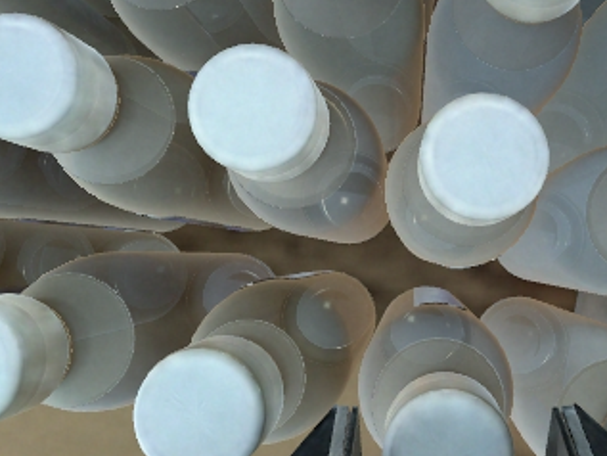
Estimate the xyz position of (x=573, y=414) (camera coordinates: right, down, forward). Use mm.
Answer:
(60, 42, 103)

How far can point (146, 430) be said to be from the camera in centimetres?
13.0

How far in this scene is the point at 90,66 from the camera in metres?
0.147

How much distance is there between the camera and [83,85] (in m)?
0.143

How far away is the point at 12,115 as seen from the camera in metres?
0.142

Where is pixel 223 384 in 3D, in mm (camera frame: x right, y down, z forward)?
(-17, 37, 127)

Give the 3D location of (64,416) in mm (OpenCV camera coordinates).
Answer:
(-143, 119, 360)

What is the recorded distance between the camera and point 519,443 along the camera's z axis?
297 mm

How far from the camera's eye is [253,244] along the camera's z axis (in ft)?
1.117

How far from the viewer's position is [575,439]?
0.097 m

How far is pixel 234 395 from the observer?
126 millimetres

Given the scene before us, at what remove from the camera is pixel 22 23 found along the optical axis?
0.143 m
